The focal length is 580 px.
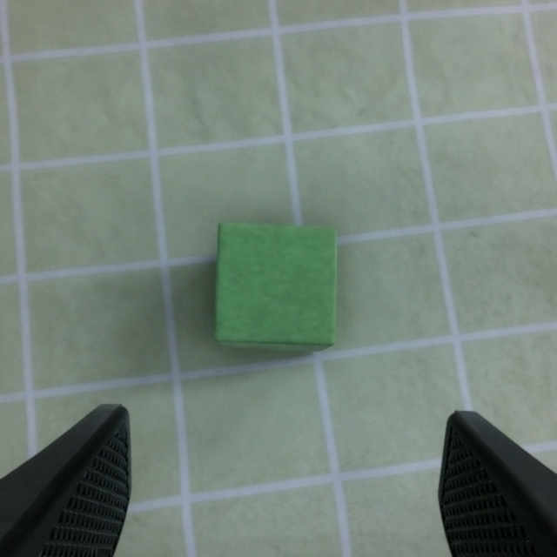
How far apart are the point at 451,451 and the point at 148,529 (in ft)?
0.34

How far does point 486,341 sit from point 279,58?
12.3cm

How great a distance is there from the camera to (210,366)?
191 millimetres

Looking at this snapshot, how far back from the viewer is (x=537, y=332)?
19.7cm

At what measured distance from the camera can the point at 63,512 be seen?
0.08m

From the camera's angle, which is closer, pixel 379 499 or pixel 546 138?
pixel 379 499

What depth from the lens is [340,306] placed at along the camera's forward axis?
19.6 cm

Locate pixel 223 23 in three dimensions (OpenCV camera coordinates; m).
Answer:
(-0.020, -0.091, 0.206)

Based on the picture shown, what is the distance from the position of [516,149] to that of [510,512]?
15.6 centimetres

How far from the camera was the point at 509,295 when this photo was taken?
0.652ft

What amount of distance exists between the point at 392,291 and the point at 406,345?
0.02 meters

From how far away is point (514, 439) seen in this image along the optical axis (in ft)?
0.62

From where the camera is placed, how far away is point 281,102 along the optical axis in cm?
20.7

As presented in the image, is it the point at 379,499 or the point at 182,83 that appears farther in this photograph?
the point at 182,83

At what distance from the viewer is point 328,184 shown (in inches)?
7.97

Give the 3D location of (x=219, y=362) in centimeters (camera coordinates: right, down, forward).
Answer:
(-2.0, 2.8, 19.2)
